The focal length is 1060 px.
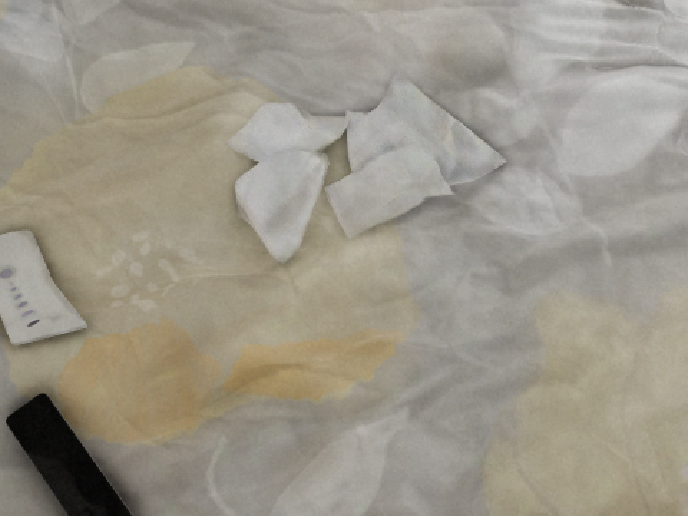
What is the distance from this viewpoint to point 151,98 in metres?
1.204

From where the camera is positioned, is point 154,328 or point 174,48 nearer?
point 154,328

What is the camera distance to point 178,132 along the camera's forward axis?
1124mm

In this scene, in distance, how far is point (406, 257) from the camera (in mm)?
1075

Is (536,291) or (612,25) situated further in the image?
(612,25)

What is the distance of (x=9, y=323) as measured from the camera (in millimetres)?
1007

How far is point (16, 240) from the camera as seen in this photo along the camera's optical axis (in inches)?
40.98

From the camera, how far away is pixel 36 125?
112.2 centimetres

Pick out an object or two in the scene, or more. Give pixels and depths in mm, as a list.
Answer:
- black power brick (72, 488): 948 mm
- white remote control (27, 293): 1020 mm
- crumpled white napkin (277, 152): 1088 mm

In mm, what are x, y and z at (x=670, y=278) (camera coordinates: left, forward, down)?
(-323, 1063, 21)

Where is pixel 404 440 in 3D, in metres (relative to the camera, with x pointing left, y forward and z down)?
(-0.057, 0.989, 0.170)

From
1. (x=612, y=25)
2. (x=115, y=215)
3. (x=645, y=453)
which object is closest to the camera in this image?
(x=645, y=453)

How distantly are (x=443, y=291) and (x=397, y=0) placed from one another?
34.7 cm

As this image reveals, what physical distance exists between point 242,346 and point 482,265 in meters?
0.251

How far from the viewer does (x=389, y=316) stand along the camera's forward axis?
42.81 inches

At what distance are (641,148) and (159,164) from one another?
490 millimetres

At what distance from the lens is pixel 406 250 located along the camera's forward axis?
1073 mm

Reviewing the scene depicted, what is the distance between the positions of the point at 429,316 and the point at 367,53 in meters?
0.301
